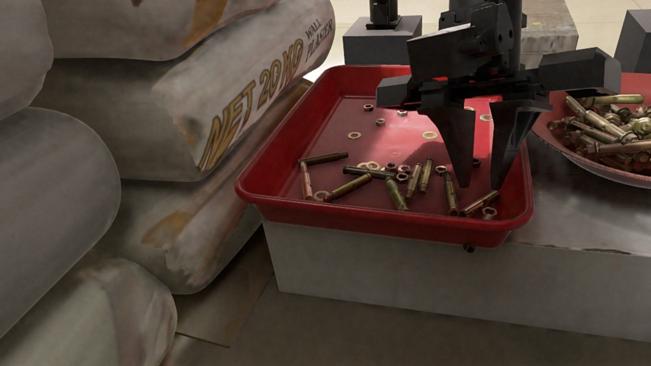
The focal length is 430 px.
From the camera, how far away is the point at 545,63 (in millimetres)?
297

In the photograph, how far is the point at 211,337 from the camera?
1.368 feet

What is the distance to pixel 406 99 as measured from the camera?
38.1 cm

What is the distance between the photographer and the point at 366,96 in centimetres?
59.0

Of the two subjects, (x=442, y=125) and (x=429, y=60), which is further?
(x=442, y=125)

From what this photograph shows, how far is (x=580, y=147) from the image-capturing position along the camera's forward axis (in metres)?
0.409

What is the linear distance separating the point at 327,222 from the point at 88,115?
218mm

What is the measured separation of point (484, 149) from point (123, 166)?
35.6cm

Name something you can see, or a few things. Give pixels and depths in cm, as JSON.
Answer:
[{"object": "whole bolt", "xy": [590, 150], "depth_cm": 37.8}, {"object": "assembled anchor bolt", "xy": [629, 136], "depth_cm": 38.0}, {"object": "sleeve", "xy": [470, 209], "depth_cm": 36.4}]

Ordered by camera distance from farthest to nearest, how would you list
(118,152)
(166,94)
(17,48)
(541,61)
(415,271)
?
(415,271)
(118,152)
(166,94)
(541,61)
(17,48)

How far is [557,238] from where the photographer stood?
1.123 ft

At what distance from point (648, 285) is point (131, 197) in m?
0.437

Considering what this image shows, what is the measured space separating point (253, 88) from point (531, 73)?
0.774 ft

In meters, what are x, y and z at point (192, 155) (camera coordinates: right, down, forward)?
(-0.107, -0.022, 0.344)

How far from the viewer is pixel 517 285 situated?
369mm

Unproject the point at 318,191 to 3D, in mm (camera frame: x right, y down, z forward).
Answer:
(-7, 8, 421)

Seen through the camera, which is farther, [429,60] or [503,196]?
[503,196]

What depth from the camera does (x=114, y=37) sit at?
0.300 meters
